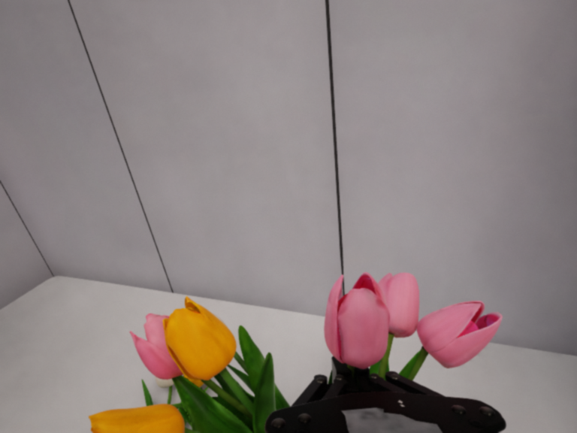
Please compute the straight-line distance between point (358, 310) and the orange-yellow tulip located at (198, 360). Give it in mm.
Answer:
97 mm
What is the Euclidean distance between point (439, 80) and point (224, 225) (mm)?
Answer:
420 mm
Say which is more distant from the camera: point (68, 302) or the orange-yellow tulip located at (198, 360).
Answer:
point (68, 302)
